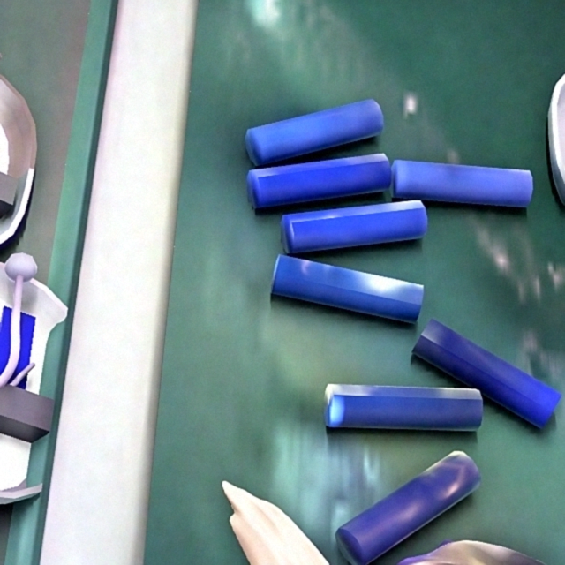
| point (357, 165) observed depth | 0.74 metres |
| nearest to cam (point (485, 362)|point (436, 48)) | Point (485, 362) |
| est. distance point (326, 332) to point (357, 165) | 0.08 metres |
| depth of point (326, 332) | 0.71 metres |
